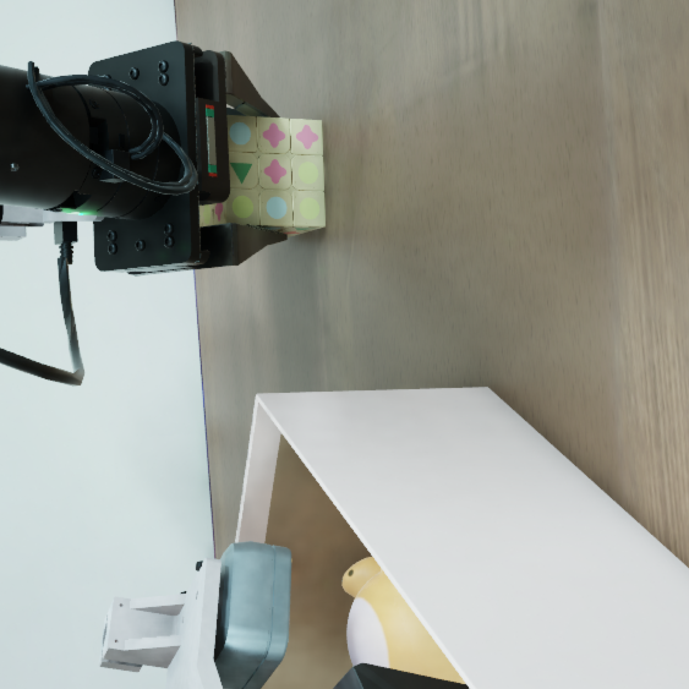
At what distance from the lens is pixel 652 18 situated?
391 mm

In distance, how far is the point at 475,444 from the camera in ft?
1.420

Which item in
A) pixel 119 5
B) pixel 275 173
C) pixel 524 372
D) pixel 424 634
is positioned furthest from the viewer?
pixel 119 5

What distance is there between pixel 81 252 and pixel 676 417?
1.680ft

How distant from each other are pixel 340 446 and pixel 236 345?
0.353 m

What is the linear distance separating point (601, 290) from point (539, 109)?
7.8 cm

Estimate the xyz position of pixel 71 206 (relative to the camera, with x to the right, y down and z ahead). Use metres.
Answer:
(-0.120, -0.061, 0.524)

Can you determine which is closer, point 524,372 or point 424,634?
point 424,634

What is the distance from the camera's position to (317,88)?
0.633 m

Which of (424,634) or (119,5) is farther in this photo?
(119,5)

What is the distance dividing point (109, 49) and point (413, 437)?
0.502 meters

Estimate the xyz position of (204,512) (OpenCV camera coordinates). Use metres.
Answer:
(-0.096, 0.115, 0.810)

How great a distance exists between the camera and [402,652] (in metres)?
0.413

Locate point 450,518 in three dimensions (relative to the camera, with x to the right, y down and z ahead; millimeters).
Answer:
(34, 56, 380)

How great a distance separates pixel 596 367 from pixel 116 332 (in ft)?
1.488

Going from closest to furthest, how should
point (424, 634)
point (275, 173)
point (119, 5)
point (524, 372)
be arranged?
point (424, 634), point (524, 372), point (275, 173), point (119, 5)

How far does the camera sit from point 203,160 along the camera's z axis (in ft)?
1.816

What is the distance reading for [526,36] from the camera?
0.456 meters

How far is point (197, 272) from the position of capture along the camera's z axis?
2.707 feet

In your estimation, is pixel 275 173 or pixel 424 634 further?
pixel 275 173

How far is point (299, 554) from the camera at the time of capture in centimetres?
47.9

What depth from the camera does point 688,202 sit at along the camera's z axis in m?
0.377

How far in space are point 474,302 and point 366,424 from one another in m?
0.090
